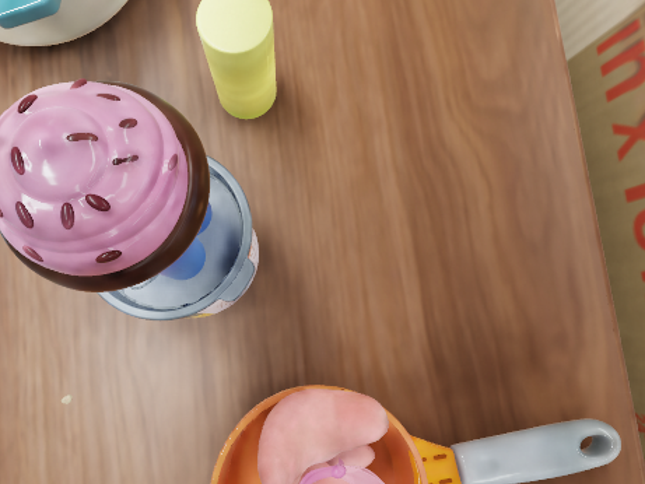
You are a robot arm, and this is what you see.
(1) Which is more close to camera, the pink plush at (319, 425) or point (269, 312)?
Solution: The pink plush at (319, 425).
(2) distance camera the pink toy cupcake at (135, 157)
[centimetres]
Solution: 8.4 cm.
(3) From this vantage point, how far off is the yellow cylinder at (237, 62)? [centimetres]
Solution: 17.8 cm.
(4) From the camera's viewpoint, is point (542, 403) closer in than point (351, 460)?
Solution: Nope.
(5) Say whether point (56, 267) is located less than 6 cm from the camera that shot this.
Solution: Nope.
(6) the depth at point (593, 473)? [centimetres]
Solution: 21.5 cm.
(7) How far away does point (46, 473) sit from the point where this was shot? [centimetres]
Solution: 19.3 cm.
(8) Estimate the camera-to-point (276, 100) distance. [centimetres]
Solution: 23.3 cm.
